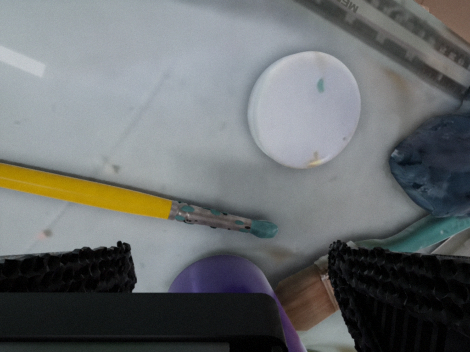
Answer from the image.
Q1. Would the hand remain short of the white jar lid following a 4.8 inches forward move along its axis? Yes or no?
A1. No

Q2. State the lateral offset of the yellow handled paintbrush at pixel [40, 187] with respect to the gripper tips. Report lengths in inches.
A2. 4.0 inches to the left

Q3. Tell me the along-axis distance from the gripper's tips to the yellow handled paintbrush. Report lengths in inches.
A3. Approximately 1.6 inches

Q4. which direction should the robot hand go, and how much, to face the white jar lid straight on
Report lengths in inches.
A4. 1.7 inches to the right, then 2.4 inches up

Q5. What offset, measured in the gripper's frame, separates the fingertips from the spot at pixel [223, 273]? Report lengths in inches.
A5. 0.2 inches to the left, then 1.4 inches down, then 2.2 inches forward

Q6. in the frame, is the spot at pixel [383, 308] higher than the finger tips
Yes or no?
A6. No

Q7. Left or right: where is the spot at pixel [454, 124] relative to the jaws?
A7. Right

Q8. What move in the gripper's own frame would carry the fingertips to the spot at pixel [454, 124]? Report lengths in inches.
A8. 5.9 inches to the right, then 2.2 inches up, then 3.5 inches forward

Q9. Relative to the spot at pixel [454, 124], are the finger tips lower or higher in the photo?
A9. Lower

